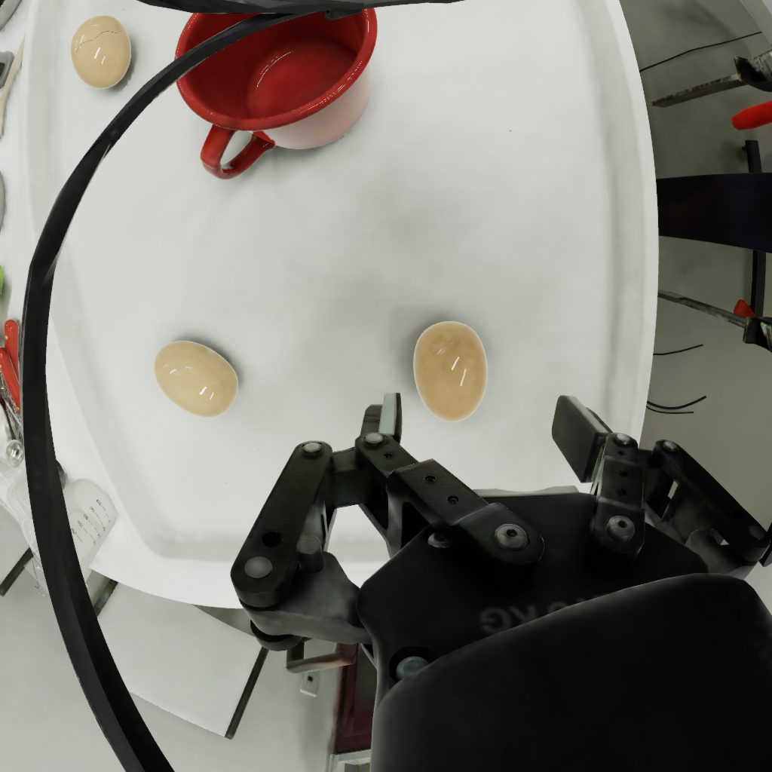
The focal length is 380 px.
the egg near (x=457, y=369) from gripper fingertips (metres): 0.042
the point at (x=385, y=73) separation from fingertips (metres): 0.203
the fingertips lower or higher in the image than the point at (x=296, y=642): higher
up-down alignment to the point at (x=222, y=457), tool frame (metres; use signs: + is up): -0.091
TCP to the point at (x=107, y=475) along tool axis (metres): 0.053
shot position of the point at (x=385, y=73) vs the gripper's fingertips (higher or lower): higher
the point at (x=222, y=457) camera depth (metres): 0.286
